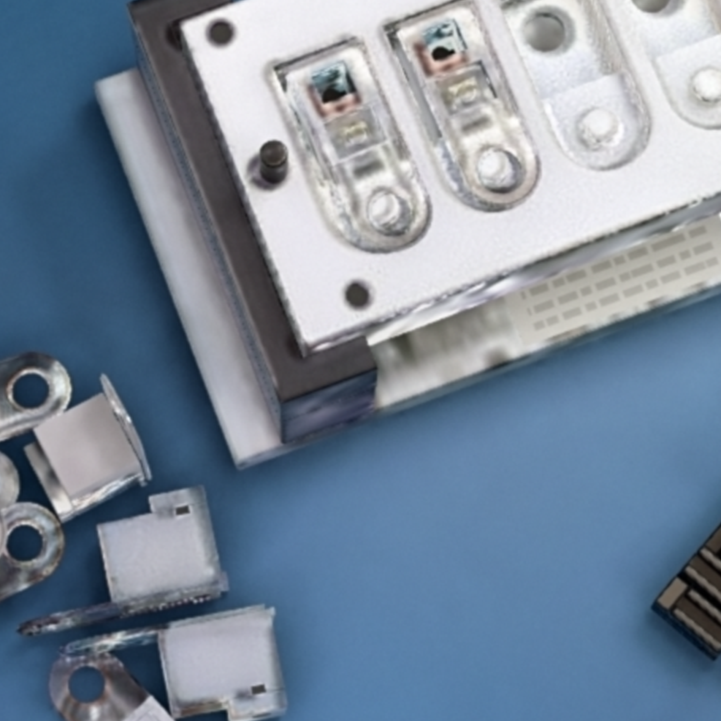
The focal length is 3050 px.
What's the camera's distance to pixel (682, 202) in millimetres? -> 635
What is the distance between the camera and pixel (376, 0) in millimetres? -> 644
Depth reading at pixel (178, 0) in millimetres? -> 645
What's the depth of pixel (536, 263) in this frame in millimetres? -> 633
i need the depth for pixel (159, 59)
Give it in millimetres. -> 642
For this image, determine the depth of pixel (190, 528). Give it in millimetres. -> 655
